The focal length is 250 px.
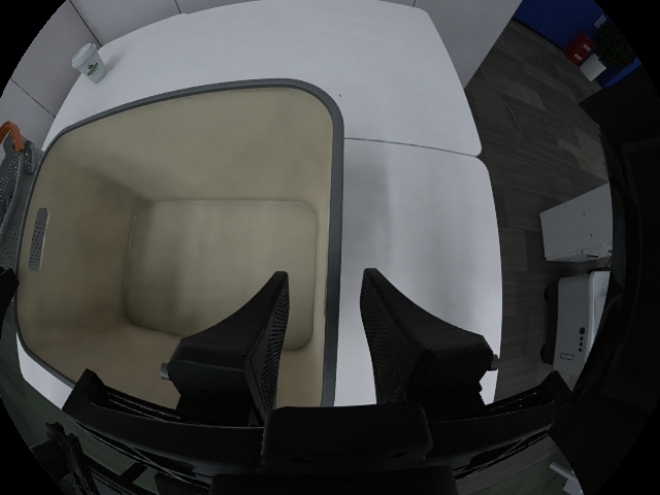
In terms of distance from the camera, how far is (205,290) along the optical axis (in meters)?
0.322

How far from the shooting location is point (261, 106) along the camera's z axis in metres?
0.174

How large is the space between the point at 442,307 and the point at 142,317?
1.529 feet

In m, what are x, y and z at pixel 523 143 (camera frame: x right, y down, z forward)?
(1.391, -0.745, 1.307)

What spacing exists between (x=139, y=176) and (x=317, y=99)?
273 millimetres

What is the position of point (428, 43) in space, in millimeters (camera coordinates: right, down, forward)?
(251, -520, 452)

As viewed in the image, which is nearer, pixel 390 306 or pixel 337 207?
pixel 390 306

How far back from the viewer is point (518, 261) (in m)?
1.142

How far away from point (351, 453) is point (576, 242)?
5.110 feet

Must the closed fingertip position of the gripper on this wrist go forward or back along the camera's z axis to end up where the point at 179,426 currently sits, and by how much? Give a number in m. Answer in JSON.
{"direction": "back", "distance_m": 0.088}

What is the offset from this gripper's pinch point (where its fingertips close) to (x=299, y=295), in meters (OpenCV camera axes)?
(-0.038, 0.046, 0.206)

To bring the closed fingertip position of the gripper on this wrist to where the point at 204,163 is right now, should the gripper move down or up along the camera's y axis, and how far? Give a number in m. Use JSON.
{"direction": "up", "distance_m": 0.114}

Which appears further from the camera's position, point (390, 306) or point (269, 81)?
point (269, 81)

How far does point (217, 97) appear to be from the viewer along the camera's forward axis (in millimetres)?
159

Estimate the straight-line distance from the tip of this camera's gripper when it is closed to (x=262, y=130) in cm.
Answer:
15.9

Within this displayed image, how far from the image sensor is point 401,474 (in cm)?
2.7

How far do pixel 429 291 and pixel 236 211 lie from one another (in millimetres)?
304

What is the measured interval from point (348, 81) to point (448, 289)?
1.347 feet

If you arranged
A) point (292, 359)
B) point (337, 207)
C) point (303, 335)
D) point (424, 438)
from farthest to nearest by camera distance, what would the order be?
1. point (303, 335)
2. point (292, 359)
3. point (337, 207)
4. point (424, 438)

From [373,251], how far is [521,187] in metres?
1.509

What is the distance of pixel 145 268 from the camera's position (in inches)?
12.66

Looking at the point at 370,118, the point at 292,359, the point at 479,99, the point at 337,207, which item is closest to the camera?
the point at 337,207

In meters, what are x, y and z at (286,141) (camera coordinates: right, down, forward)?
(-0.041, -0.100, 0.219)

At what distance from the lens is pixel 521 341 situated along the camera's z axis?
106.0cm

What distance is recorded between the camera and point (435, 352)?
0.159 feet

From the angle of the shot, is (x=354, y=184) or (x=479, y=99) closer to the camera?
(x=354, y=184)

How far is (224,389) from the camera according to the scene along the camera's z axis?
1.98 inches
